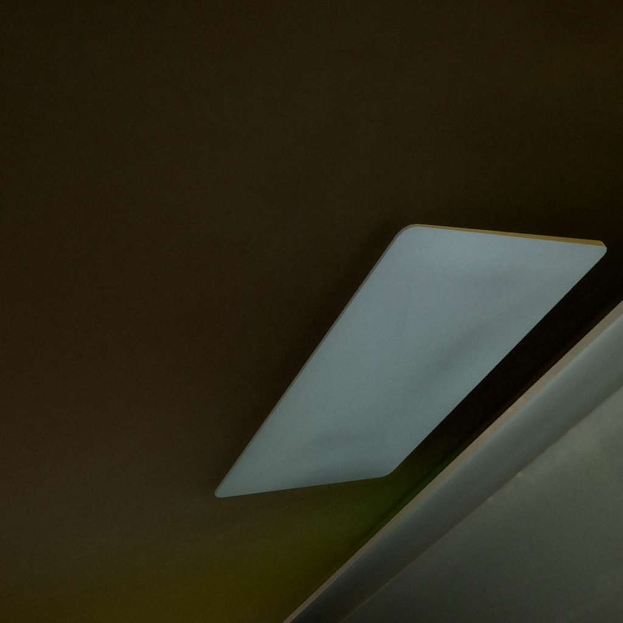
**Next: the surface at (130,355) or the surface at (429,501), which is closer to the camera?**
That would be the surface at (130,355).

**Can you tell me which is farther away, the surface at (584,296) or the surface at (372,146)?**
That would be the surface at (584,296).

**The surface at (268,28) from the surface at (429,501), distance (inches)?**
It comes to 9.5 inches.

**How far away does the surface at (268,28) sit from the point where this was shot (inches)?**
4.3 inches.

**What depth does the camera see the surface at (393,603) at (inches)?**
Somewhere near 15.4 inches.

